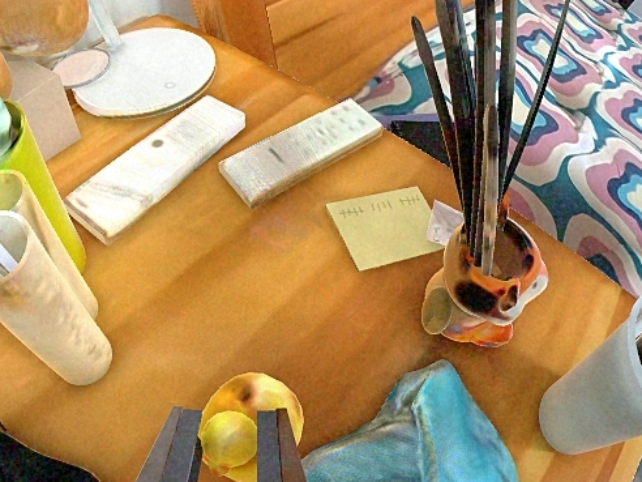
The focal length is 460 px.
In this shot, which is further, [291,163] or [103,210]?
[291,163]

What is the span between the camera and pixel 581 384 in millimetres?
223

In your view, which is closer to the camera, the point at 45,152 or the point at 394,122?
the point at 45,152

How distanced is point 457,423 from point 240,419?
139 mm

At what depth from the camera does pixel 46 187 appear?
0.743 feet

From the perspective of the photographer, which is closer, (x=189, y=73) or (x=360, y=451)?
(x=360, y=451)

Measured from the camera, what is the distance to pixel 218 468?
16.8 centimetres

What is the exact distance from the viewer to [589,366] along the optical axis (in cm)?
22.1

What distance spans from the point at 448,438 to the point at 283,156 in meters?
0.233

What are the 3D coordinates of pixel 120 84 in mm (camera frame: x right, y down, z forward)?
(-184, -145, 385)

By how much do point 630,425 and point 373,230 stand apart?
0.214 meters

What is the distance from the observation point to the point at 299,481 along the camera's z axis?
13.1 cm

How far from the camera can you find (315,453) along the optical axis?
0.233m

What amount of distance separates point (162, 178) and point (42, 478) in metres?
0.221

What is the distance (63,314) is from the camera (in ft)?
0.627

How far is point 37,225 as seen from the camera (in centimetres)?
18.9

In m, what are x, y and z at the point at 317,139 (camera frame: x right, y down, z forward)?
(-0.002, -0.082, 0.367)
